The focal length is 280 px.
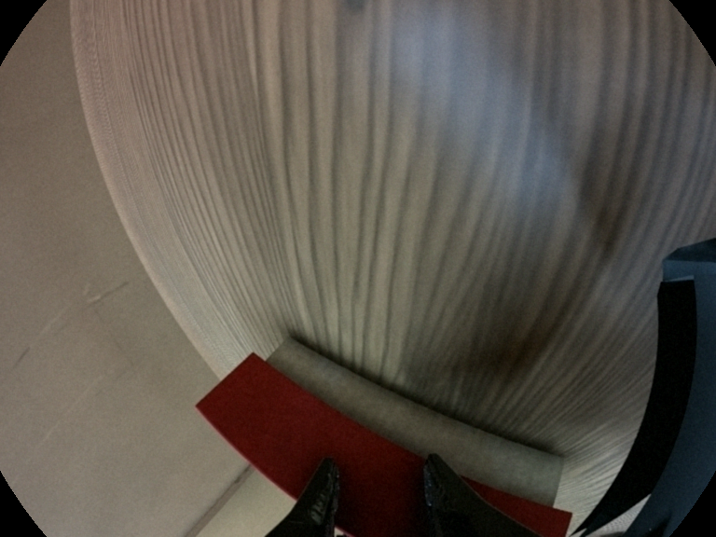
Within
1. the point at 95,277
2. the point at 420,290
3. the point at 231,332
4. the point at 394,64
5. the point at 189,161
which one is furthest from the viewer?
the point at 95,277

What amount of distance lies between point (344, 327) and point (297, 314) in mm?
29

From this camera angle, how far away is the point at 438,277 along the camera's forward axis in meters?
0.07

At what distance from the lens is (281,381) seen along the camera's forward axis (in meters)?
0.12

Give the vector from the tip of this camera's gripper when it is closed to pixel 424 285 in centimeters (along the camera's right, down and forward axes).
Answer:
(1.1, -6.7, -0.7)

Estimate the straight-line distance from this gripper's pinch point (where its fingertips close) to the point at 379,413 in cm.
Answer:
3.3

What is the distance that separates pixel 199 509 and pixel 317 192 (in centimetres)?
110.5

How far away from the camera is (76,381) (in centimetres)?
27.0

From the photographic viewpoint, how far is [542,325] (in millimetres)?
63

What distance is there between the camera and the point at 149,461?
16.52 inches

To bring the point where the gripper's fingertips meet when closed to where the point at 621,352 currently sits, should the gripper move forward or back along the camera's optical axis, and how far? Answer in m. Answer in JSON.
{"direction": "back", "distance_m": 0.034}

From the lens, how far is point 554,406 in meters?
0.08

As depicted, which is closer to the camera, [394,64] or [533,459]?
[394,64]

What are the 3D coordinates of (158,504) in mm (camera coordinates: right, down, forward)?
(-546, 645, 439)

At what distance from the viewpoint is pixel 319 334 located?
0.13 m

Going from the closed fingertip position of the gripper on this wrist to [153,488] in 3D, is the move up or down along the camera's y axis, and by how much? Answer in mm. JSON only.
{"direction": "down", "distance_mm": 485}

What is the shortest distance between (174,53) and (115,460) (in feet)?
2.30

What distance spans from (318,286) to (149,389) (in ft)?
1.79

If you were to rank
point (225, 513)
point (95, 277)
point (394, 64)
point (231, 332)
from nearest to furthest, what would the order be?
point (394, 64)
point (231, 332)
point (95, 277)
point (225, 513)

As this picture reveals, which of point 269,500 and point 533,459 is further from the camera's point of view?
point 269,500

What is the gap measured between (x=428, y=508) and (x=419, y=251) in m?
0.09

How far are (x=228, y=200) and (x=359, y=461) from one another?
0.388 ft

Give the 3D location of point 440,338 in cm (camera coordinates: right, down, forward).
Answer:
(2.7, 2.3, 8.8)

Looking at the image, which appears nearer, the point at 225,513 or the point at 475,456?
the point at 475,456

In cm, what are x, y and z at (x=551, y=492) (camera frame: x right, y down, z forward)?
(8.6, 9.9, 7.6)

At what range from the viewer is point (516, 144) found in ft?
0.15

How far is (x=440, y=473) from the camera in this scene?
0.226ft
